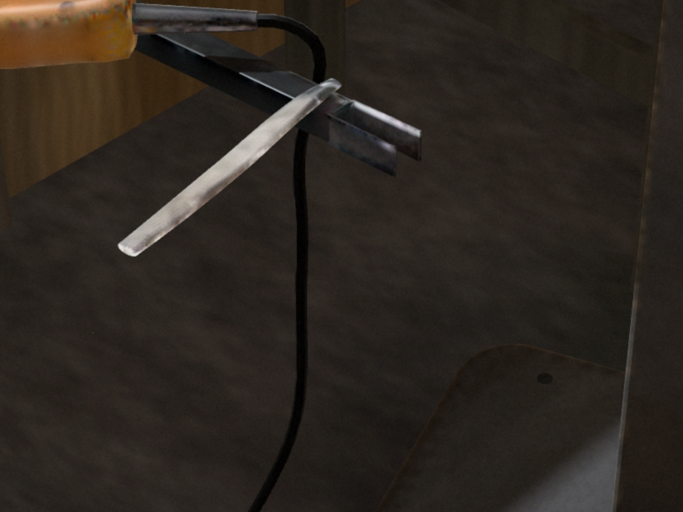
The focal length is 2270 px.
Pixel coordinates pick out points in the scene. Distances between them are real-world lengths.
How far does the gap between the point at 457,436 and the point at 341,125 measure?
59.3 centimetres

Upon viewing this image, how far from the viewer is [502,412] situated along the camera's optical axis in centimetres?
167.8

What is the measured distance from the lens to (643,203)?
1231 millimetres

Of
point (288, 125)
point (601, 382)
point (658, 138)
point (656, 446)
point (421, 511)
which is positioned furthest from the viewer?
point (601, 382)

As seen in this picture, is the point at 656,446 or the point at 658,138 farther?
the point at 656,446

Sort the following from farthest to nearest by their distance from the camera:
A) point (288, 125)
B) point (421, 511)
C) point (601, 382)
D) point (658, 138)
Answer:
point (601, 382) → point (421, 511) → point (658, 138) → point (288, 125)

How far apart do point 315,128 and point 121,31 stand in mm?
107

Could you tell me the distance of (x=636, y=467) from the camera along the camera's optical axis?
134.8 centimetres

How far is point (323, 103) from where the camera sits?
111.5cm

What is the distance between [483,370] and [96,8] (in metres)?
0.670

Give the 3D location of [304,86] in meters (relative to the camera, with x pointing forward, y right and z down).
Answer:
(1.127, -0.018, -0.084)

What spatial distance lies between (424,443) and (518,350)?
0.407 ft

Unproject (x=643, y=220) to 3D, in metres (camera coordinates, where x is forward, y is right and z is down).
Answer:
(1.238, 0.164, -0.019)

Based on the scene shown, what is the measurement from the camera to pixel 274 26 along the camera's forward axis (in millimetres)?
1132

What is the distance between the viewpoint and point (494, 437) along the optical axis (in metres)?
1.658

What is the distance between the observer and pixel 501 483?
63.82 inches

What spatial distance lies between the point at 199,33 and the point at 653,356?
32.8cm

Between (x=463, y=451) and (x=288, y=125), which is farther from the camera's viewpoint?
(x=463, y=451)

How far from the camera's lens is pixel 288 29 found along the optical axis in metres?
1.132

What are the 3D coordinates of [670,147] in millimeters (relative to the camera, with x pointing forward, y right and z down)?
(1199, 174, -57)

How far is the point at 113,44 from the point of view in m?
1.129

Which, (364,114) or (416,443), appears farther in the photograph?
(416,443)

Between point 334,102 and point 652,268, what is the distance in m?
0.236
